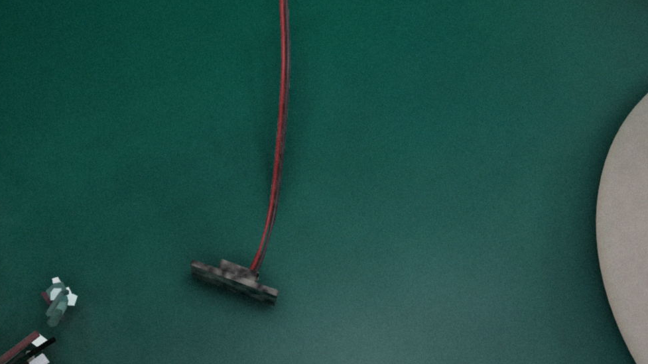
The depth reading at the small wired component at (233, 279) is 7.0 inches.
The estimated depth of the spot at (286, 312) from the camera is 7.4 inches.
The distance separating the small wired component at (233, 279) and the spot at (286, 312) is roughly 0.7 inches.
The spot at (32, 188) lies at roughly 7.5 inches from the camera.
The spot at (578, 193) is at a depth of 8.3 inches.
